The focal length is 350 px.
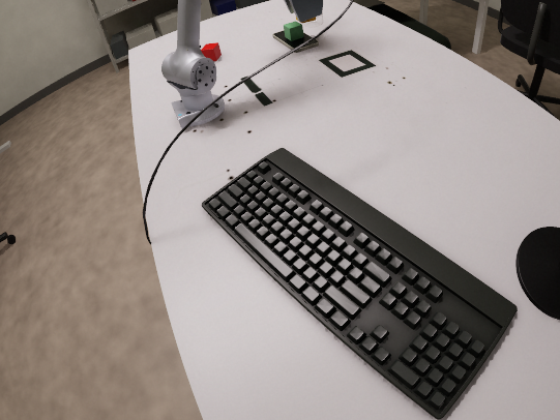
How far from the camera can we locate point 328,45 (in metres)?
0.851

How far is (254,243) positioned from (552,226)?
447 mm

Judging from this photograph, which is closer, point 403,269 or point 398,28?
point 403,269

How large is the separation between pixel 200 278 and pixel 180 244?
72mm

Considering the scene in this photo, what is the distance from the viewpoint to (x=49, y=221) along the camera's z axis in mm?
1731

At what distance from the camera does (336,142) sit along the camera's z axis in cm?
59.7

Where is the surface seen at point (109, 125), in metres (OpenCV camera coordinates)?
(-1.223, -0.582, 2.237)

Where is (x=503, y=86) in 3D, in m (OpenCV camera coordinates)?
(0.501, -0.281, 0.641)

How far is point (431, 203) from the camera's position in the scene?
482 millimetres

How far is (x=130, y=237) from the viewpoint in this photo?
154.9 cm

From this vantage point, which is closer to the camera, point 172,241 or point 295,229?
point 295,229

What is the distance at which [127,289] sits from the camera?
1.372m

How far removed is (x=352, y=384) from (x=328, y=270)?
0.471 feet

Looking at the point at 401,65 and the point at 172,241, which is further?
the point at 401,65

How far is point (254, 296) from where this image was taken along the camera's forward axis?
1.446 feet

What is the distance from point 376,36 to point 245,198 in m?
0.642

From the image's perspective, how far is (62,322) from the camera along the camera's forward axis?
131.1 cm

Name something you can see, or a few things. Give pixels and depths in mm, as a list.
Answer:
- keyboard (431,334): 351 mm
